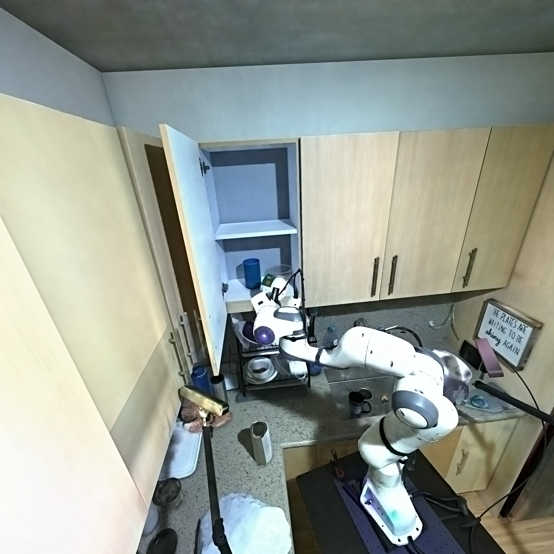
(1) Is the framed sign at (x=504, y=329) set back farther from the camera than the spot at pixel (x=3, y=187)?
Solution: Yep
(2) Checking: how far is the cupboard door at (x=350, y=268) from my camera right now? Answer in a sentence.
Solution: From the lens, the cupboard door at (x=350, y=268) is about 123 cm away.
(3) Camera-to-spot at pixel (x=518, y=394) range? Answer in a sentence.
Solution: Looking through the camera, the spot at pixel (x=518, y=394) is about 136 cm away.
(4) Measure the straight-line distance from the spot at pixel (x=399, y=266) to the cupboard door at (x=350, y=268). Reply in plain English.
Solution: Straight-line distance, the spot at pixel (x=399, y=266) to the cupboard door at (x=350, y=268): 25 cm.
